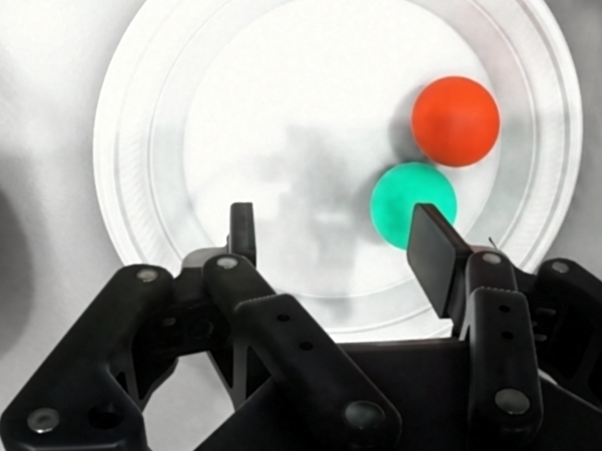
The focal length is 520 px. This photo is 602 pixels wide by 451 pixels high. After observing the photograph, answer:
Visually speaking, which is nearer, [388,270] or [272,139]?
[272,139]

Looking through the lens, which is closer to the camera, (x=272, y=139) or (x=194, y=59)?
(x=194, y=59)

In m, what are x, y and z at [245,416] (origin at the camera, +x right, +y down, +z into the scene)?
(-0.008, 0.031, 0.082)

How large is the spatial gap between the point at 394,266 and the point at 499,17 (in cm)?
13.4

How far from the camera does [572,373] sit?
12.2cm

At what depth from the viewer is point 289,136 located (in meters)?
0.235

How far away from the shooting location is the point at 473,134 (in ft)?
0.666

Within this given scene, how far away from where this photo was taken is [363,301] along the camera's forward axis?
277mm

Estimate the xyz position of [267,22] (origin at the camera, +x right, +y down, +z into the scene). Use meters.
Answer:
(-0.013, -0.086, 0.211)

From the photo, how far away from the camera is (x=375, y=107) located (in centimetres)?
23.4

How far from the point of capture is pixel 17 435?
0.221 feet

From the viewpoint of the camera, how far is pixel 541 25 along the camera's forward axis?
0.201 metres

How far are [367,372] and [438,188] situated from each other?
0.141 m

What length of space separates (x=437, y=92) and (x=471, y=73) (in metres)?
0.038

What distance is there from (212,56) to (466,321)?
155mm

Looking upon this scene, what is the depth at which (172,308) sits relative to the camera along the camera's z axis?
0.373 feet

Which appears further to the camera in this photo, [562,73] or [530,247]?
[530,247]

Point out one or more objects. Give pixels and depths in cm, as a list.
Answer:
- red ball [451,118]: 20.3 cm
